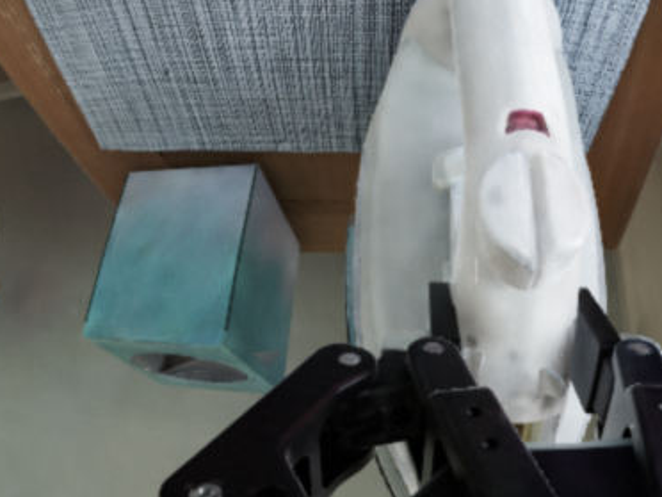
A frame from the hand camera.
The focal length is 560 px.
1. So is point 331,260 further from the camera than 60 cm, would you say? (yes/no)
Yes
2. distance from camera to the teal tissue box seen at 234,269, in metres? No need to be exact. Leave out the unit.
0.34
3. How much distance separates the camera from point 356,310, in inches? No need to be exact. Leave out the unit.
9
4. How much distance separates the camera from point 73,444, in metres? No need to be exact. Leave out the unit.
0.73
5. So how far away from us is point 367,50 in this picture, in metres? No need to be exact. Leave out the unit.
0.28
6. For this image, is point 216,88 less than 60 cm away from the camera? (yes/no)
Yes
